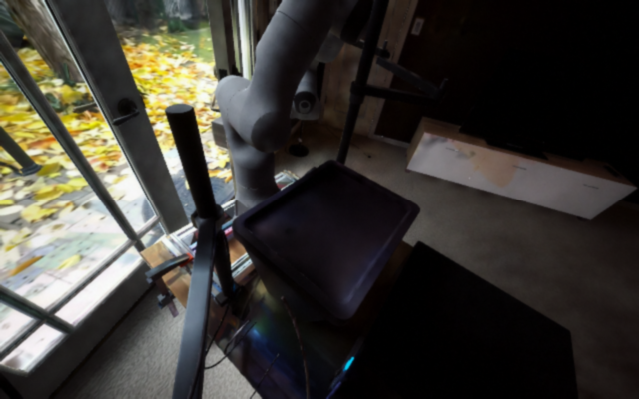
The distance from point (x=443, y=199) to the dark tapered bin at (x=325, y=225) is 81.0 inches.
Of point (x=214, y=205) and the dark tapered bin at (x=325, y=225), the shallower in depth is point (x=214, y=205).
Point (x=255, y=73) appears at a camera distance of 17.9 inches.
The estimated depth of point (x=235, y=92) from the camera is 19.3 inches.
As for point (x=207, y=290) and point (x=184, y=284), the farther away is point (x=184, y=284).
